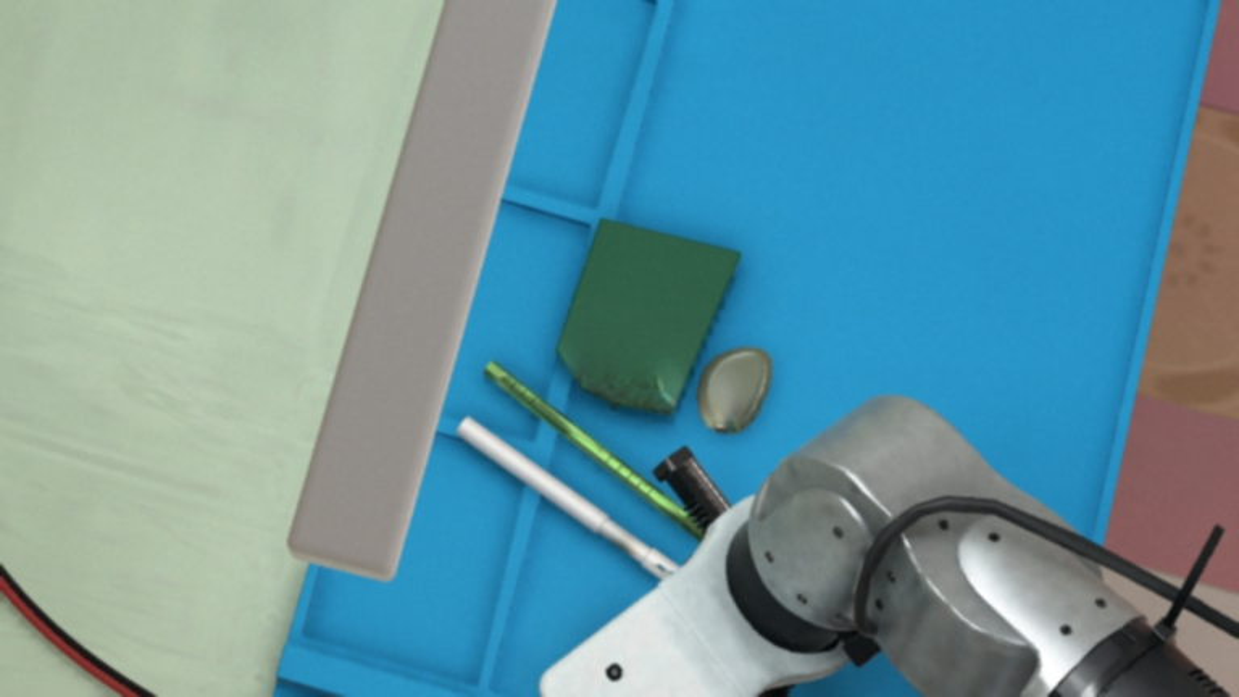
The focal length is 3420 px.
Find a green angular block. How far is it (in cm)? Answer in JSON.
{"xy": [629, 271], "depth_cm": 133.9}
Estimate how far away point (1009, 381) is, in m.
1.342
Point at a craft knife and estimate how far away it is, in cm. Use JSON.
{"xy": [525, 465], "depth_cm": 132.0}
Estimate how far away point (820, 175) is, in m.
1.365
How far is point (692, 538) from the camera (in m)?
1.322
